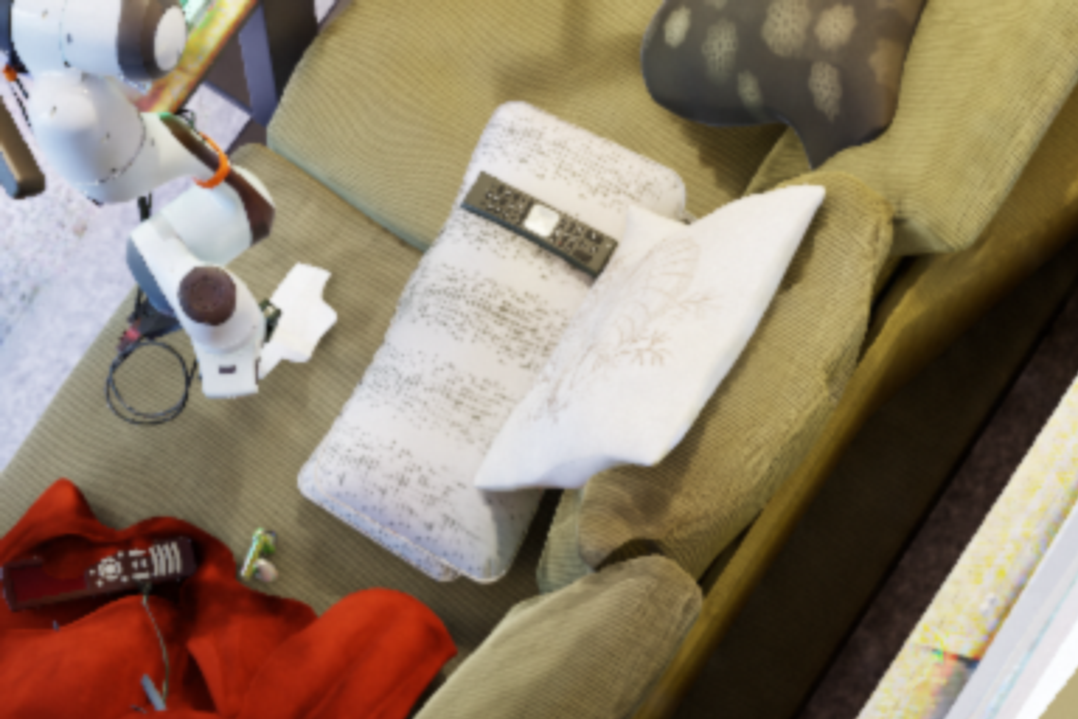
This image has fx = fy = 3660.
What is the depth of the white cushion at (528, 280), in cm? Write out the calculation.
Real size ≈ 56.6 cm
Endpoints: (400, 538), (600, 137)
Size in the image = √((600 - 400)² + (538 - 137)²) = 448 px
Depth = focal length × real size / size in the image = 3660 × 56.6 / 448 = 462.4 cm
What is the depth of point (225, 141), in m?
5.08
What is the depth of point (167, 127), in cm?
409.7
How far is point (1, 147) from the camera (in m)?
3.68
